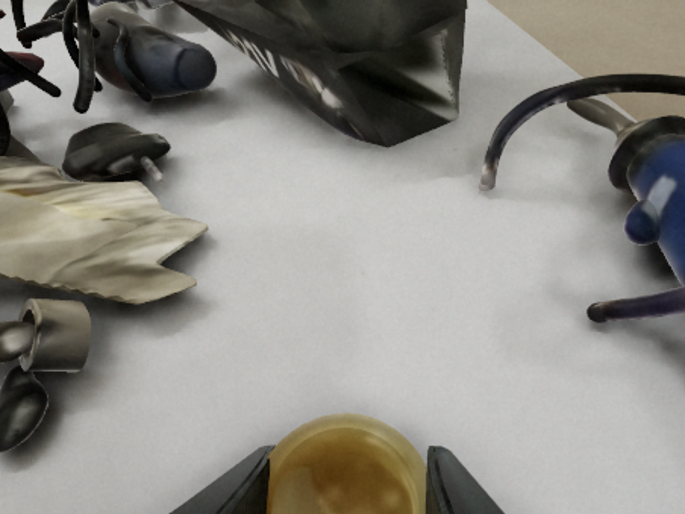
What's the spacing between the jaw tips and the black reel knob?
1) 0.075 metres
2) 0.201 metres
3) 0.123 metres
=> 1
